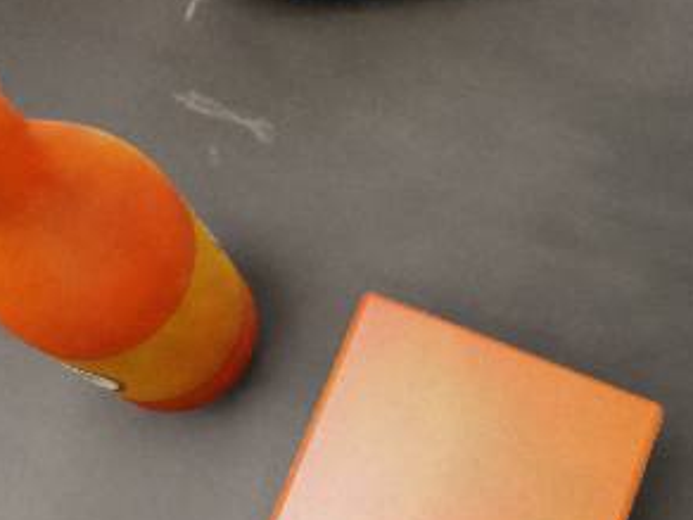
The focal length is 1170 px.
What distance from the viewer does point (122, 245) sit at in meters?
0.156

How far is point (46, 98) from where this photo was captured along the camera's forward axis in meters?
0.247

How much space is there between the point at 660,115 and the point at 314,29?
71 millimetres

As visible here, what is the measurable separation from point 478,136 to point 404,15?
3.1cm

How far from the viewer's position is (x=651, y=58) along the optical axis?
23.3cm

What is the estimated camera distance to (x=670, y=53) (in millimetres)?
233

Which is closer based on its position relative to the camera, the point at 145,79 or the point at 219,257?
the point at 219,257

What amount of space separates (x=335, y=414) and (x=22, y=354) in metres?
0.086

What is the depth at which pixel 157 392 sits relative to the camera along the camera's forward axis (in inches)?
7.95

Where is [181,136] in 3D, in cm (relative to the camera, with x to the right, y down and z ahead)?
(-3.4, -2.5, 24.0)

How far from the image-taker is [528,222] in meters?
0.226

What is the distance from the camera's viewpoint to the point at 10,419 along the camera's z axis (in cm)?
22.7

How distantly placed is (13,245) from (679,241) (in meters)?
0.129

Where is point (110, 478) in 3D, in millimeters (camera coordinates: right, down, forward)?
(-45, 42, 222)

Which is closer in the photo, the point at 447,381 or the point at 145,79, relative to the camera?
the point at 447,381

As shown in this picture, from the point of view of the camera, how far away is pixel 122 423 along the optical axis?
0.736ft

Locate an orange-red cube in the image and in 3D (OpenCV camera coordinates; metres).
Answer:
(397, 461), at (0.007, 0.029, 0.169)

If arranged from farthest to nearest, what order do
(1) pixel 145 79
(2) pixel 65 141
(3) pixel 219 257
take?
(1) pixel 145 79
(3) pixel 219 257
(2) pixel 65 141
